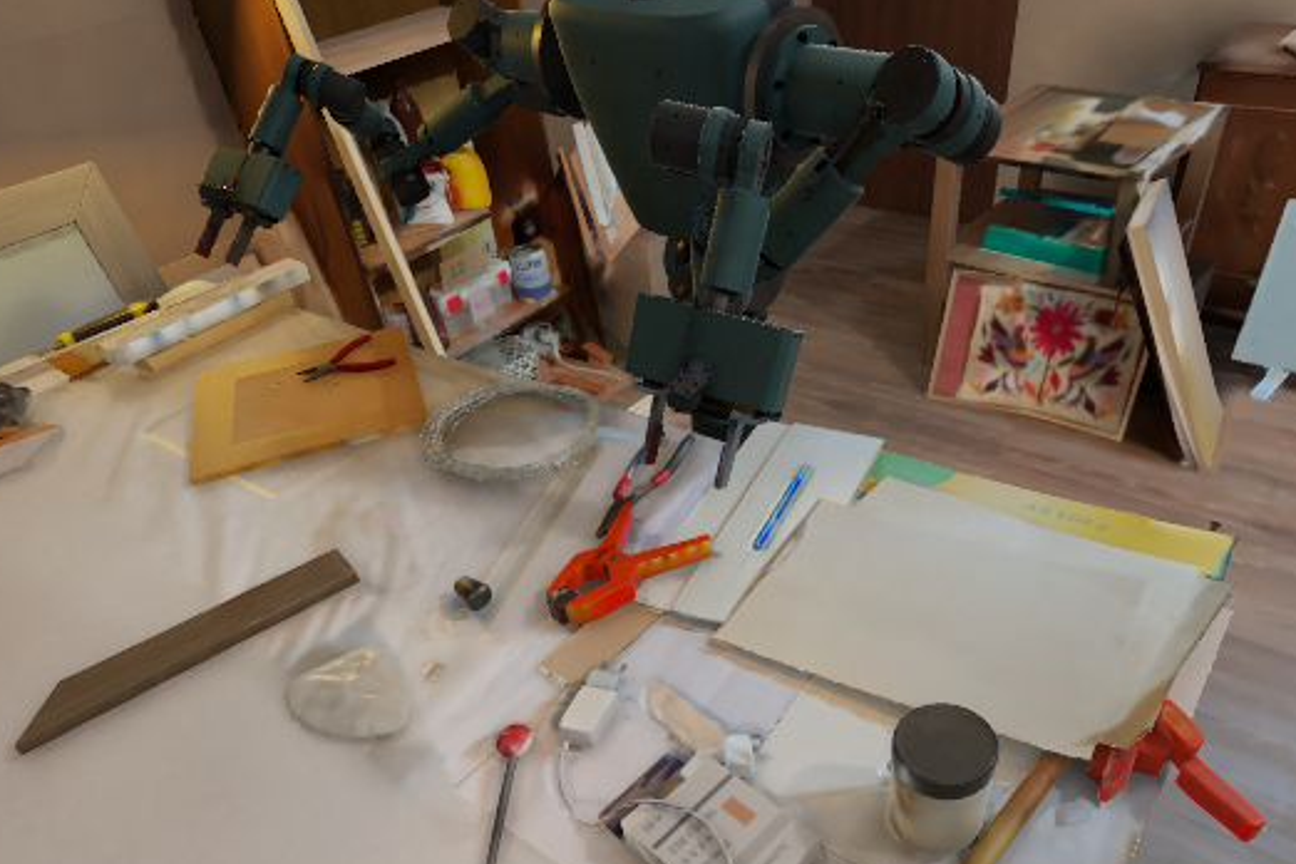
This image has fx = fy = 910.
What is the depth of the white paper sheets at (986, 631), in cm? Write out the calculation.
True size: about 29.8 cm
Endpoints: (777, 567), (1121, 673)
Size in pixels = sqrt((1121 - 777)^2 + (673 - 567)^2) = 360 px
Depth = focal length * true size / size in pixels = 910 * 29.8 / 360 = 75.3 cm
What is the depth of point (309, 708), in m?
0.745
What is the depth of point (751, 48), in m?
1.012
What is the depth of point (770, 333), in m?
0.782
